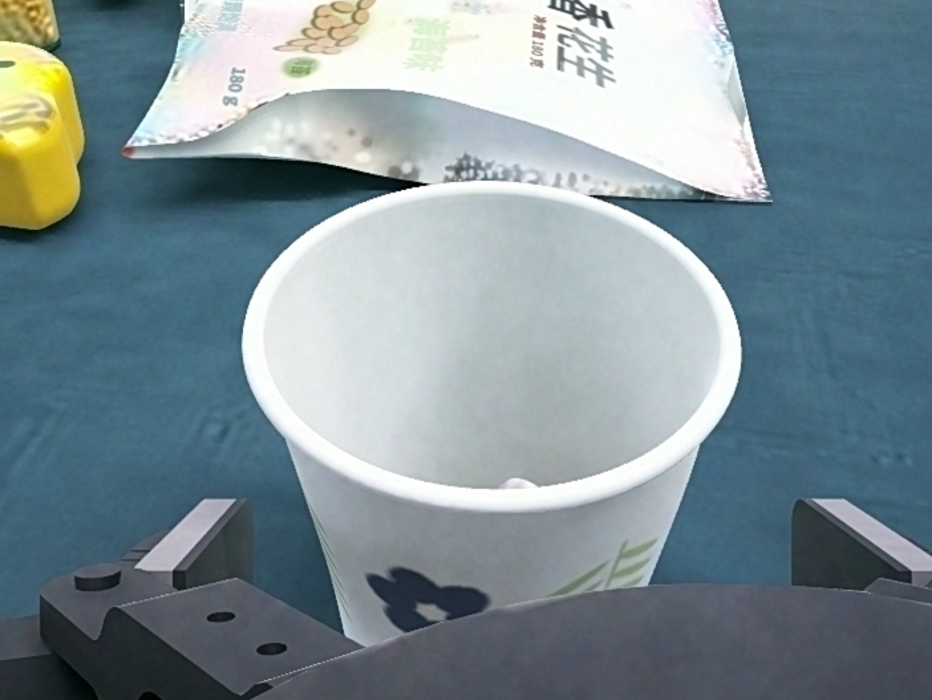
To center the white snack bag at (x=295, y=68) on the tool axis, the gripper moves 6cm left and 11cm up.
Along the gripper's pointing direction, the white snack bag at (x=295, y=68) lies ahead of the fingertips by 16cm.
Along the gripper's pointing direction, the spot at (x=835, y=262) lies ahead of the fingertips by 14cm.
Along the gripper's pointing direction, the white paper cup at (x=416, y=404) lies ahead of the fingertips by 4cm.
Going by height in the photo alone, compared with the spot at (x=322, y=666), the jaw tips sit higher.
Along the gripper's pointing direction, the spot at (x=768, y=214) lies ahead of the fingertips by 16cm.
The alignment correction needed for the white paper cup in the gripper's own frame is 2cm left and 2cm up.
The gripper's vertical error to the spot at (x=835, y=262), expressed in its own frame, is 5cm up.
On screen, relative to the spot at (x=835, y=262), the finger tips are lower.
